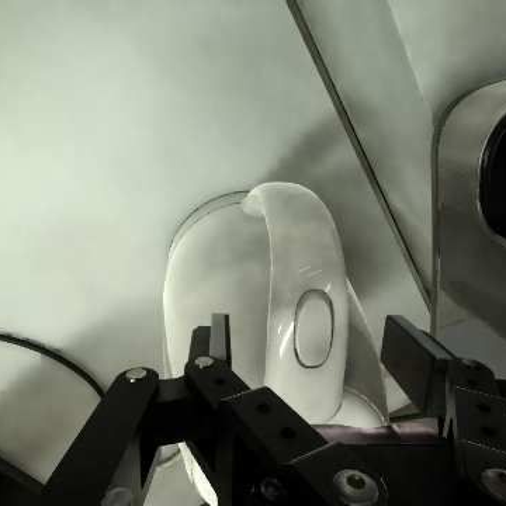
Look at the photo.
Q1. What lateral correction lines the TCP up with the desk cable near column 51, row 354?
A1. Left: 21.8 cm.

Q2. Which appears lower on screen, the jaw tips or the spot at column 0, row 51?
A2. The jaw tips.

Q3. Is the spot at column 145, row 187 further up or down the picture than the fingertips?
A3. Up.

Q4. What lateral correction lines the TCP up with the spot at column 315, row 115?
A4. Right: 4.8 cm.

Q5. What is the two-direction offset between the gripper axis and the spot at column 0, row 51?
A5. Left: 20.4 cm and up: 14.5 cm.

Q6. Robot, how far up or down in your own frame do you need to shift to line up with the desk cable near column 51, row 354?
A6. Down: 13.9 cm.

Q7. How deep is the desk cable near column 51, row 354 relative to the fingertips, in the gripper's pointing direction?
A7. 23.7 cm.

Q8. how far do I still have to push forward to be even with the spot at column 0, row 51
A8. 19.5 cm.

